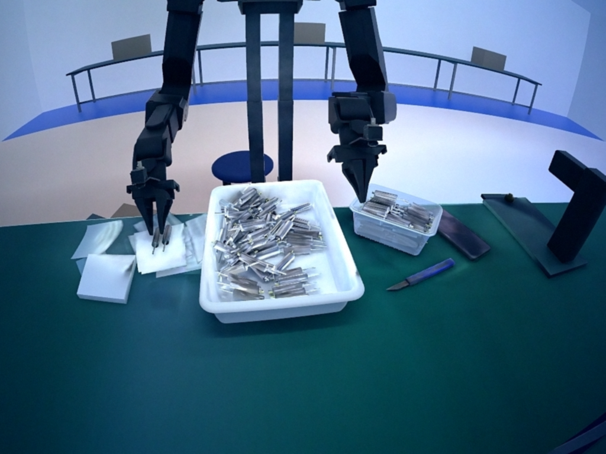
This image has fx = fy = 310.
Operator: Where along the depth axis is the spot at (489, 197), counting from the camera in centimeters? Tell me briefly.
Robot: Maybe 80.6 cm.
Operator: I'd like the distance from the camera to the spot at (243, 210). I need it in centimeters. Tell me briefly.
Robot: Estimated at 63.7 cm.
Operator: From where this photo was taken, how far away is the spot at (89, 224) in centimeters? Tell me briefly.
Robot: Depth: 64.3 cm.
Operator: distance from the spot at (252, 100) to the spot at (343, 347) in centimeters? Tell me briefly.
Robot: Around 73.1 cm.
Operator: Tell me if the spot at (343, 347) is farther away than the spot at (252, 100). Answer yes or no.
Robot: no
Operator: Nearer to camera: the spot at (593, 233), or the spot at (413, 389)? Tell me briefly.
Robot: The spot at (413, 389) is in front.
Operator: Work out how far the spot at (413, 389) is from the spot at (243, 210). I need it in centimeters. Tell me briefly.
Robot: Straight line: 46.5 cm.
